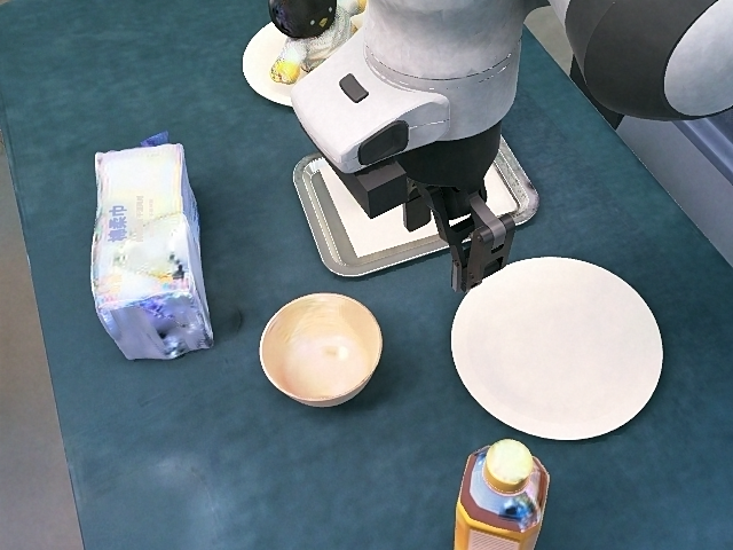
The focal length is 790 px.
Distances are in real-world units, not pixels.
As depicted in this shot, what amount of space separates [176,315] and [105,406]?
0.125 m

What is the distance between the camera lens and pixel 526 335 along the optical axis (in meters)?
0.812

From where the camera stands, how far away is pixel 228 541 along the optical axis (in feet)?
2.362

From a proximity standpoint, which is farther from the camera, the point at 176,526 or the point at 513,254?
the point at 513,254

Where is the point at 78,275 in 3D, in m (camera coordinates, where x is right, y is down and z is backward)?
(-0.333, 0.001, -0.908)

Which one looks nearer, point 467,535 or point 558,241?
point 467,535

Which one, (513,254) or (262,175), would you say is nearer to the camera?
(513,254)

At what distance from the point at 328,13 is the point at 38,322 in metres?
1.151

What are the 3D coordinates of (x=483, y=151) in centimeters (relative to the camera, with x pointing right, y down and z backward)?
(7.1, -7.5, -47.6)

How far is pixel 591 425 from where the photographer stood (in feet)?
2.422

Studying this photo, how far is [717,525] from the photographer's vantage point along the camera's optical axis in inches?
27.33

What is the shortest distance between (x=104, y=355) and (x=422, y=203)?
0.426 metres

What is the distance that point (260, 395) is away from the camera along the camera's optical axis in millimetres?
802

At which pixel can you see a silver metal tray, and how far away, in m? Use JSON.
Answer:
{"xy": [314, 191], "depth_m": 0.949}

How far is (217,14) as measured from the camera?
116.3 centimetres

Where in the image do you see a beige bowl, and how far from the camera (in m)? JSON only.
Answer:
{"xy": [337, 362], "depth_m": 0.811}

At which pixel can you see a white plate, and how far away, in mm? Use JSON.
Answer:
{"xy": [576, 372], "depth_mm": 783}

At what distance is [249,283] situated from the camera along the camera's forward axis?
2.894ft

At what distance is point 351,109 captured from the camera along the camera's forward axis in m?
0.429

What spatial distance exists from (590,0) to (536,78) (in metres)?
0.726
